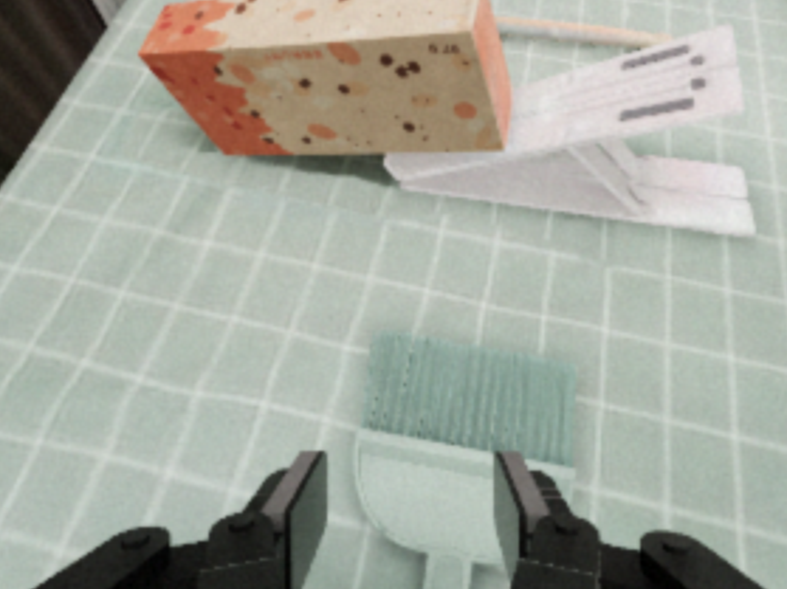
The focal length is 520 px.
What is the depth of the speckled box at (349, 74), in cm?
33.0
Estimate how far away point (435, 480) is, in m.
0.282
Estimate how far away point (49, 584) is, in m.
0.086
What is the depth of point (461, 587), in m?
0.257
